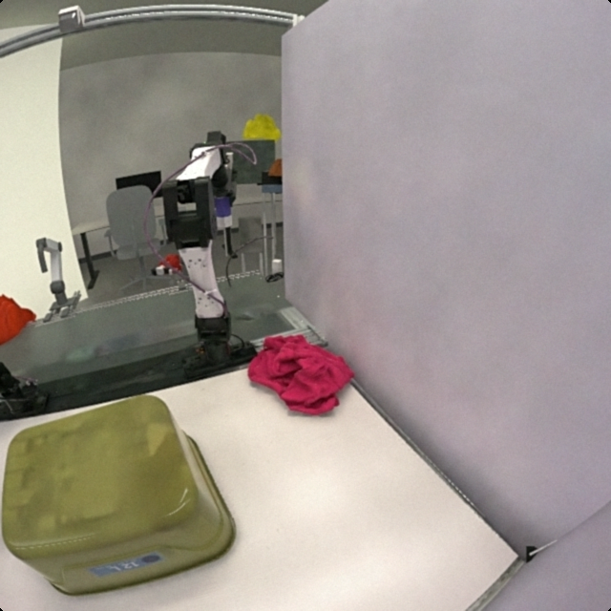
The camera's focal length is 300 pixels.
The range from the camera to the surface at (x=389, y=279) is 550 mm.
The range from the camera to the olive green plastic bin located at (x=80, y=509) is 236 mm.
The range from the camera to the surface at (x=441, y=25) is 262 mm.
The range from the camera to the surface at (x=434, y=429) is 506 mm.
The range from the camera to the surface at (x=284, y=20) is 593 mm.
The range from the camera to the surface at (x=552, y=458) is 275 mm.
